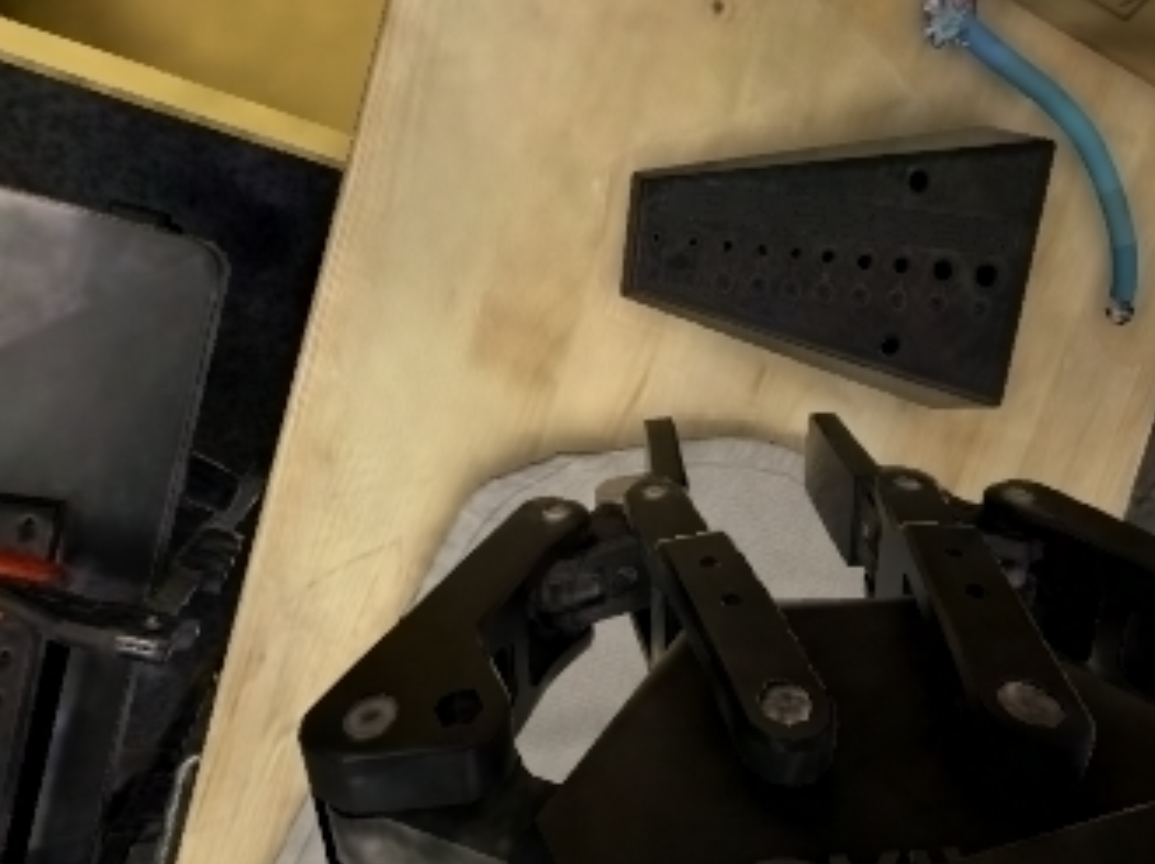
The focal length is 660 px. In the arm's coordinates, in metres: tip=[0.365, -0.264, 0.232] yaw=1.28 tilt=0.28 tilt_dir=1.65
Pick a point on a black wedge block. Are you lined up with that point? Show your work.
Black wedge block: pixel (733, 250)
Going straight down, the gripper lands at: (599, 349)
Offset right in the picture ≈ 0.058 m
Offset up in the picture ≈ 0.046 m
Picture right, in the arm's axes = (cos(yaw), sin(yaw)) = (cos(1.28), sin(1.28)) = (0.287, 0.958)
Picture up, in the arm's axes = (-sin(yaw), cos(yaw)) = (-0.958, 0.287)
Move = offset right × picture right + offset up × picture up = 0.058 × (0.287, 0.958) + 0.046 × (-0.958, 0.287) = (-0.027, 0.069) m
New position = tip + move = (0.365, -0.264) + (-0.027, 0.069) = (0.338, -0.195) m
Distance to move = √((-0.027)² + 0.069²) = 0.074 m
Lined up (within 0.02 m)? 0.074 ≥ 0.02, so no
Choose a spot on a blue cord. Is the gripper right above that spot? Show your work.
Blue cord: pixel (1090, 145)
Going straight down, the gripper lands at: (599, 349)
Offset right in the picture ≈ 0.276 m
Offset up in the picture ≈ 0.094 m
Picture right, in the arm's axes = (cos(yaw), sin(yaw)) = (cos(1.28), sin(1.28)) = (0.287, 0.958)
Picture up, in the arm's axes = (-sin(yaw), cos(yaw)) = (-0.958, 0.287)
Move = offset right × picture right + offset up × picture up = 0.276 × (0.287, 0.958) + 0.094 × (-0.958, 0.287) = (-0.011, 0.291) m
New position = tip + move = (0.365, -0.264) + (-0.011, 0.291) = (0.354, 0.027) m
Distance to move = √((-0.011)² + 0.291²) = 0.291 m
Lined up (within 0.02 m)? 0.291 ≥ 0.02, so no
